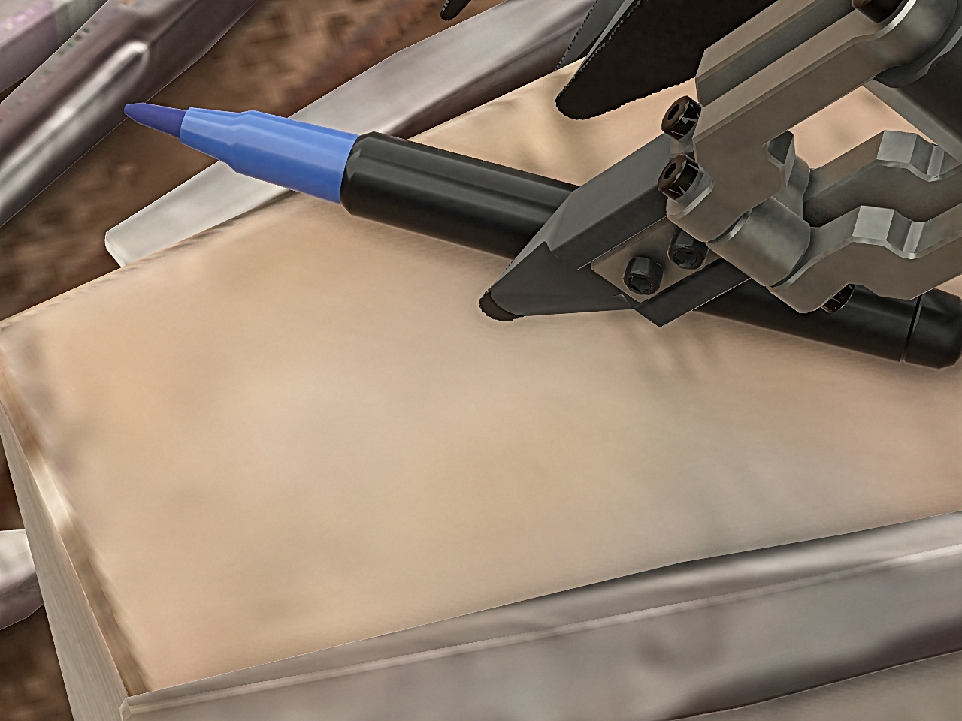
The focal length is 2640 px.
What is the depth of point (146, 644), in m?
0.386
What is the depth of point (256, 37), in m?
0.634
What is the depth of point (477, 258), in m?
0.423
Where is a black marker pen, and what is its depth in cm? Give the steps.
Position in the image: (506, 214)
Edges: (336, 204), (355, 134)
Size in pixels = √((355 − 336)² + (204 − 134)²) = 73 px
Real size ≈ 1.1 cm
Depth = focal length × real size / size in pixels = 2640 × 1.1 / 73 = 39.8 cm
